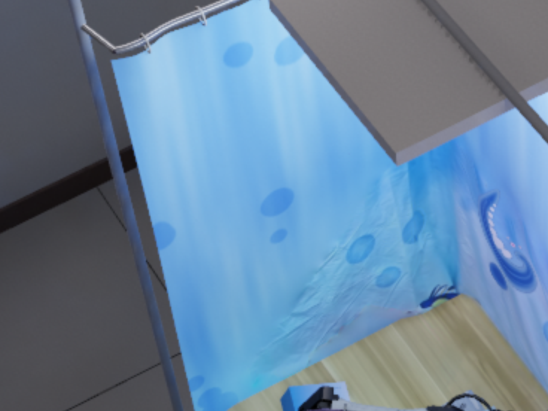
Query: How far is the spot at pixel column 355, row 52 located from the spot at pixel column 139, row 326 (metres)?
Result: 2.43
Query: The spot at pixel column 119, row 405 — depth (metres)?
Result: 5.52
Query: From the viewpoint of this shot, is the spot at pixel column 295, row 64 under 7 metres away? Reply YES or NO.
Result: YES
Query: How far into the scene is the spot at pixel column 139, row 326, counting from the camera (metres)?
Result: 5.67
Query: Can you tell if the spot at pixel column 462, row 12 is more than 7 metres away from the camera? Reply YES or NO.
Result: NO
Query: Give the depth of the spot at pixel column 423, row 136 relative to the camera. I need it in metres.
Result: 3.22
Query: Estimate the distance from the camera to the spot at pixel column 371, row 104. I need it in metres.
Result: 3.27
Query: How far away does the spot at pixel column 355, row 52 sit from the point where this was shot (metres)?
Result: 3.34
